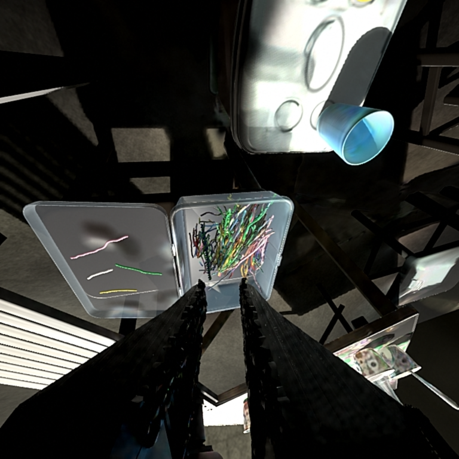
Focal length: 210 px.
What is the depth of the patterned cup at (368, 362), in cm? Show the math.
True size ≈ 7.7 cm
Opposite edges: (358, 352), (383, 377)
Apparent size = sqrt((383 - 358)^2 + (377 - 352)^2) = 35 px
Distance from the camera = focal length * true size / apparent size = 210 * 7.7 / 35 = 46.2 cm
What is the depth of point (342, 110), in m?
0.302
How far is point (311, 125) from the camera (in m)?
0.351
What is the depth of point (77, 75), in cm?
40.9
